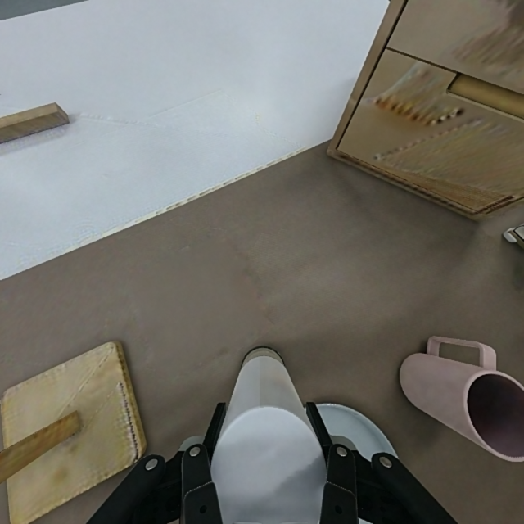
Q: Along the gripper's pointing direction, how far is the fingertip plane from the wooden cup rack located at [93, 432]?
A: 11.8 centimeters
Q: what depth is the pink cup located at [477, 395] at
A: 23.6 centimeters
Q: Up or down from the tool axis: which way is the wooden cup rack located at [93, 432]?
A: Down
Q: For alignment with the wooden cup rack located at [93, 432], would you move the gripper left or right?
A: Left
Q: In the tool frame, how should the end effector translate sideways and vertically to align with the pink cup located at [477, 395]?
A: Right 28.3 centimeters, then down 4.8 centimeters
